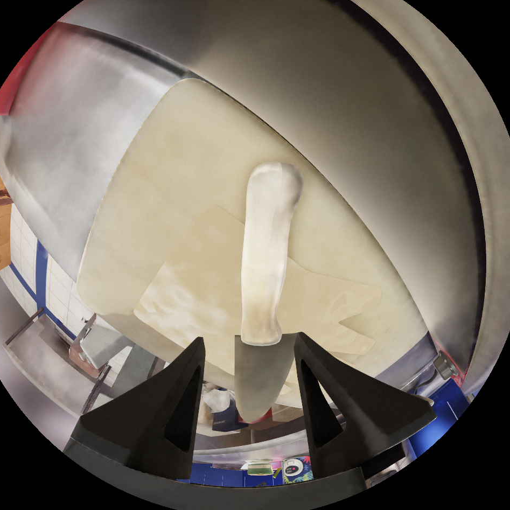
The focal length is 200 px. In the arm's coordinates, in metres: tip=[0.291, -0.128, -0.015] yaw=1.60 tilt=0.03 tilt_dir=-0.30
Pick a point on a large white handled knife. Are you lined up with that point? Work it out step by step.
Large white handled knife: pixel (266, 369)
Going straight down, the gripper lands at: (249, 310)
Offset right in the picture ≈ 0.018 m
Offset up in the picture ≈ -0.089 m
Picture right, in the arm's axes = (cos(yaw), sin(yaw)) = (cos(1.60), sin(1.60)) = (-0.029, 1.000)
Picture up, in the arm's axes = (-sin(yaw), cos(yaw)) = (-1.000, -0.029)
Move = offset right * picture right + offset up * picture up = 0.018 * (-0.029, 1.000) + (-0.089) * (-1.000, -0.029) = (0.088, 0.021) m
New position = tip + move = (0.291, -0.128) + (0.088, 0.021) = (0.379, -0.107) m
Length of the move = sqrt(0.088^2 + 0.021^2) = 0.090 m
Lined up (within 0.02 m)? 0.090 >= 0.02, so no
